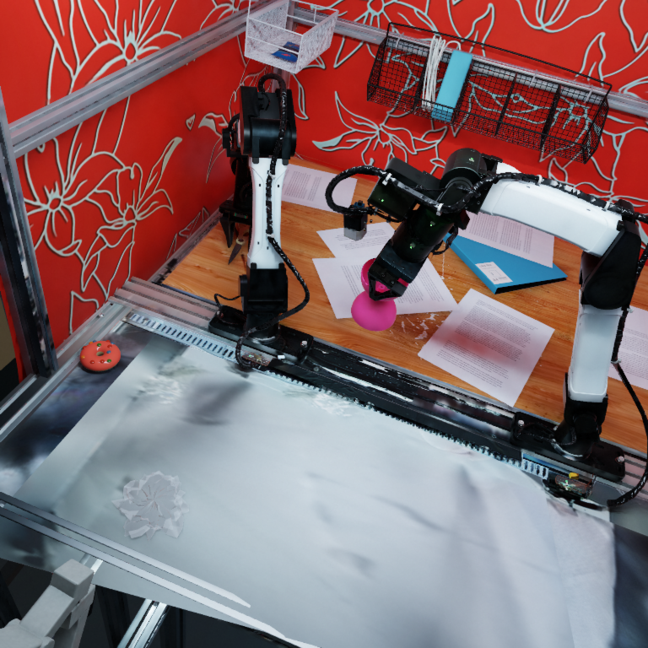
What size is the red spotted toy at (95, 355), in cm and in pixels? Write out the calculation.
Actual size ≈ 6.7 cm
Edges: (80, 355), (120, 355)
Size in the image = 120 - 80 = 40 px
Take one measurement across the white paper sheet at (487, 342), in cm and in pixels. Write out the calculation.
Actual size ≈ 21.1 cm
Edges: (444, 319), (533, 368)
Size in the image = √((533 - 444)² + (368 - 319)²) = 102 px
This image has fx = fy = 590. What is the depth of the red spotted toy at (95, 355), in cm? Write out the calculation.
Distance = focal length · actual size / size in the image = 590 · 6.7 / 40 = 98.8 cm
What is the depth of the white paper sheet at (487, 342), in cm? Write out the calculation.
Distance = focal length · actual size / size in the image = 590 · 21.1 / 102 = 122.0 cm
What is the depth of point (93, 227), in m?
1.055
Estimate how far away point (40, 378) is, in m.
1.012
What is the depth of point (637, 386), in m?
1.237
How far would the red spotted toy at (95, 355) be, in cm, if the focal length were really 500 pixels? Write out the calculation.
Distance = focal length · actual size / size in the image = 500 · 6.7 / 40 = 83.8 cm
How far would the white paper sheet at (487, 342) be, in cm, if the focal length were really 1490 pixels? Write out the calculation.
Distance = focal length · actual size / size in the image = 1490 · 21.1 / 102 = 308.2 cm
